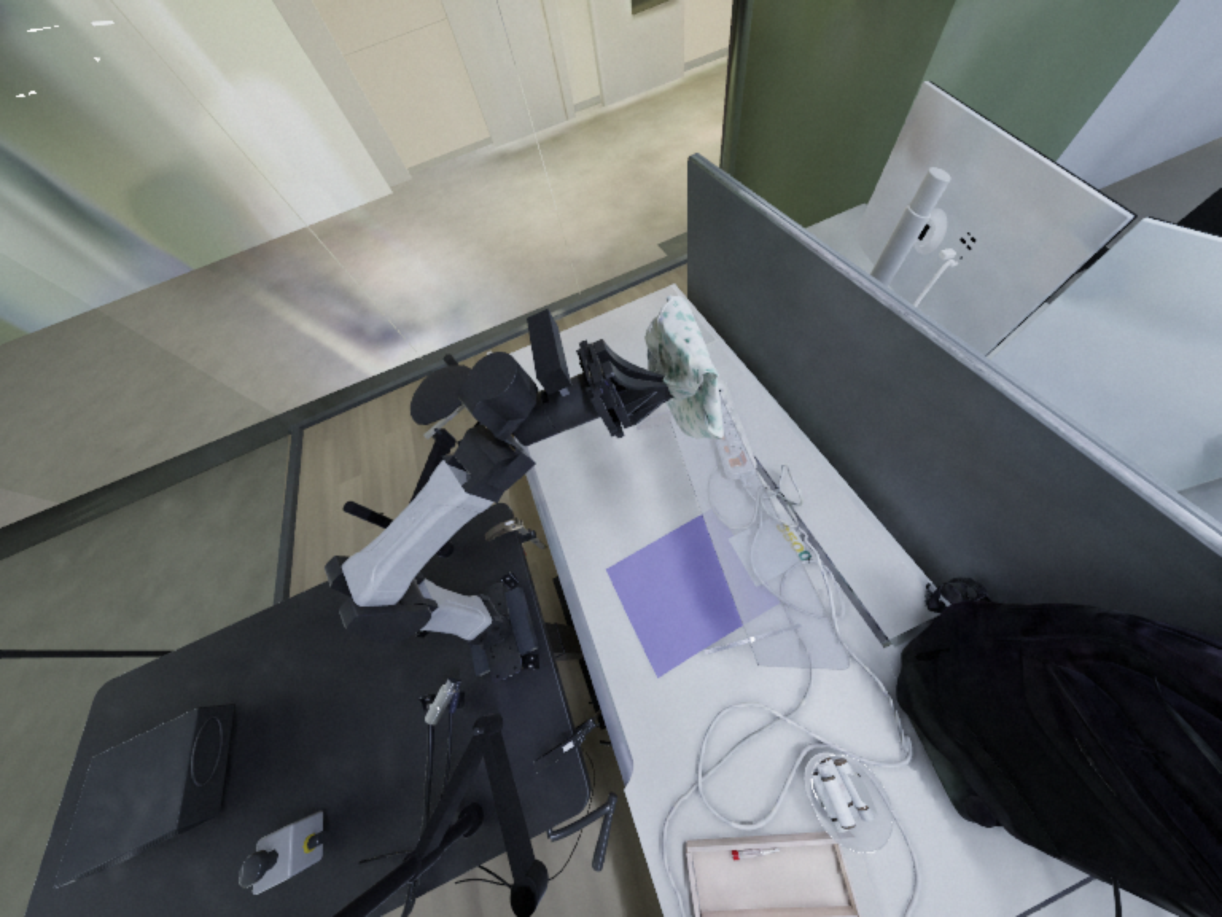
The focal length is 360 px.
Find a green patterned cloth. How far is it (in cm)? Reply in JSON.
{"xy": [697, 405], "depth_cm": 45.5}
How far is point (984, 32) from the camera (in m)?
1.037
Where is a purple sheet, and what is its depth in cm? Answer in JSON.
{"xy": [696, 599], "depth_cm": 82.3}
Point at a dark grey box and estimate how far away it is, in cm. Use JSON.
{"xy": [145, 771], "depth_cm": 74.1}
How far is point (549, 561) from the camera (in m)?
1.664
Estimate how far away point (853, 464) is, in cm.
90.6
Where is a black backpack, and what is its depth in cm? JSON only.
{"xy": [1047, 725], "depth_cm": 46.6}
